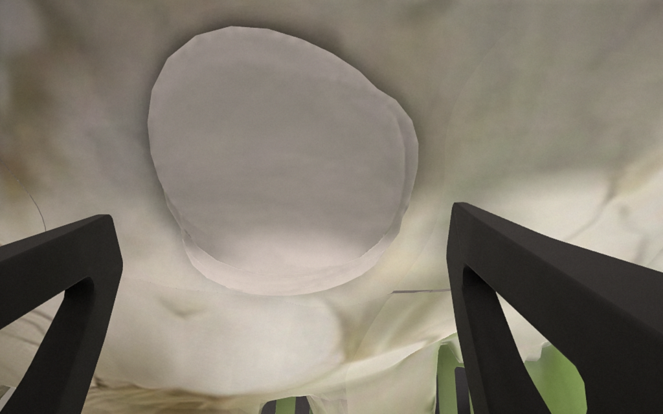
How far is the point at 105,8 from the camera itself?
0.344 feet

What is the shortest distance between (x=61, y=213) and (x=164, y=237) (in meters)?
0.027

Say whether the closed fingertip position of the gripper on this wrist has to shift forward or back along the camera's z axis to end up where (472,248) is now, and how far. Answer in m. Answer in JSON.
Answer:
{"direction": "back", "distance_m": 0.021}

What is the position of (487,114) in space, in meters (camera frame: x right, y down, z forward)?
(0.038, -0.022, 0.136)

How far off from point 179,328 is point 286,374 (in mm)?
46

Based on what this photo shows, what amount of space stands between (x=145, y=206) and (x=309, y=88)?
6.2 cm

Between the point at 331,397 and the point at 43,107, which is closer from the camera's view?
the point at 43,107

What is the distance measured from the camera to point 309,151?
115 mm

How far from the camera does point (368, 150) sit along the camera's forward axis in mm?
115

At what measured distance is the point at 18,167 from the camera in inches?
5.34

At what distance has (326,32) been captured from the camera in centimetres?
11.4

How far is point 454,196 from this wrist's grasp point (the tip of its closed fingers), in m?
0.058

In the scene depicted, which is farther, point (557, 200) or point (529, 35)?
point (557, 200)

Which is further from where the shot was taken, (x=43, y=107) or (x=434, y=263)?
(x=434, y=263)

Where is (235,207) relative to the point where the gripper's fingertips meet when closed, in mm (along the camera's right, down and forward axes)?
(-11, -6, 6)

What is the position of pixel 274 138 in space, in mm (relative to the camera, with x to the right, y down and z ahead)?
(-11, -14, 113)

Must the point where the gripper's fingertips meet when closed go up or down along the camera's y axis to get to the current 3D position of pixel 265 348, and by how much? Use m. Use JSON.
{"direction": "down", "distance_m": 0.042}

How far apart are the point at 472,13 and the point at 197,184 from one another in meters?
0.068

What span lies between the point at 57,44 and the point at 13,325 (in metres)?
0.122

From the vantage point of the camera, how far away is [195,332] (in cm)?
18.2

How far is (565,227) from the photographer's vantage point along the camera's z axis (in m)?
0.179

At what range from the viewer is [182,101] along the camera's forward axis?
106mm

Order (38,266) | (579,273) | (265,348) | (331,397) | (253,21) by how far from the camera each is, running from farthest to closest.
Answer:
(331,397), (265,348), (253,21), (38,266), (579,273)

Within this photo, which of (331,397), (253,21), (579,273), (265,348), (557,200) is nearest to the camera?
(579,273)

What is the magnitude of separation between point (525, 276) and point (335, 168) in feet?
0.170

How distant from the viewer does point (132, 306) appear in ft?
0.575

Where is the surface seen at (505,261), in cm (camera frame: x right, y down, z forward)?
(2.6, 0.8, 8.4)
